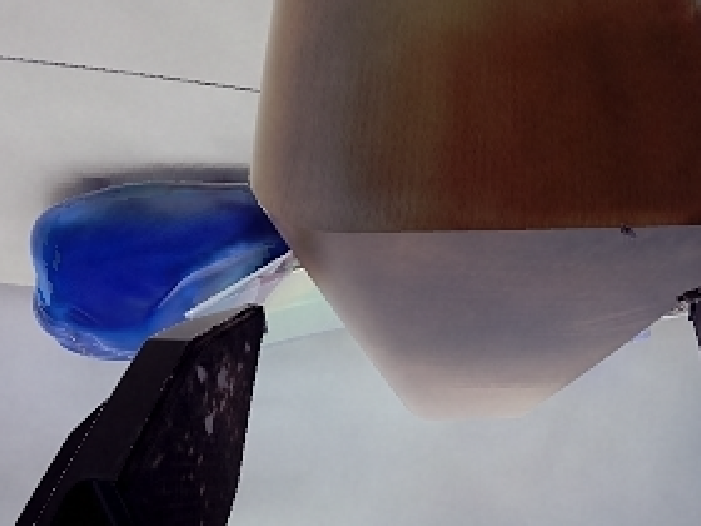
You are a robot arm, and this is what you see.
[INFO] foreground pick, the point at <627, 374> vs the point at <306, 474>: The point at <306, 474>.
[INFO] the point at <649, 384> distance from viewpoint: 33.7 inches.
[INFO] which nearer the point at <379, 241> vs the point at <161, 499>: The point at <379, 241>.
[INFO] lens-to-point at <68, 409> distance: 23.9 inches.
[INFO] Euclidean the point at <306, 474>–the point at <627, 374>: 18.5 inches.
